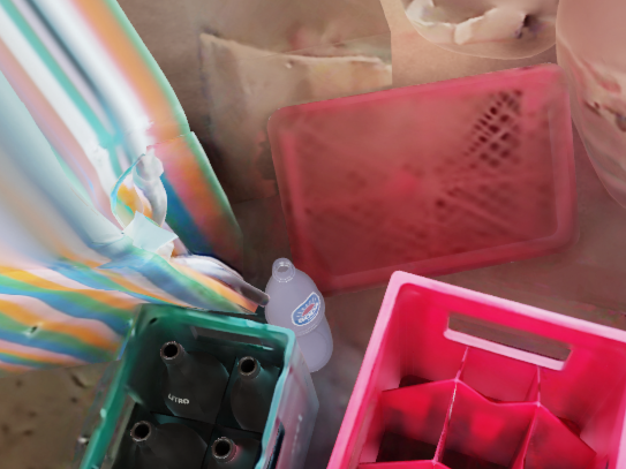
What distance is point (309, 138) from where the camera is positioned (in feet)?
4.045

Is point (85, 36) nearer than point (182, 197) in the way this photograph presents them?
Yes

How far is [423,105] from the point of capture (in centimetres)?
124.3

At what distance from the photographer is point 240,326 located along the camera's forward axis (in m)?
1.034

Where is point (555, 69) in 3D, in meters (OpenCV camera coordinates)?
(0.385, -0.263, 1.254)

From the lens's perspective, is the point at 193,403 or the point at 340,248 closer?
the point at 193,403

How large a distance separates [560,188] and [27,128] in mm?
974

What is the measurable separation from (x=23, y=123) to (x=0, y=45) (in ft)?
0.246

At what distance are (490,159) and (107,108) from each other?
0.688 metres

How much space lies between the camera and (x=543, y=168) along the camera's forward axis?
1.252 m

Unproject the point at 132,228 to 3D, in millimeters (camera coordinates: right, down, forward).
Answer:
(-148, -5, 691)

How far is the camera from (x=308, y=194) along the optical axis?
4.139 ft

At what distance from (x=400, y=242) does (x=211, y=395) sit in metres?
0.380

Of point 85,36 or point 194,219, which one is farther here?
point 194,219

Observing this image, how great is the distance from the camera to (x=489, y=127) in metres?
1.228

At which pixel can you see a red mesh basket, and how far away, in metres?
(407, 152), 1.236 metres

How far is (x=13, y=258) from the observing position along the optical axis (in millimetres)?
667

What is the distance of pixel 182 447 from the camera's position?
3.481 feet
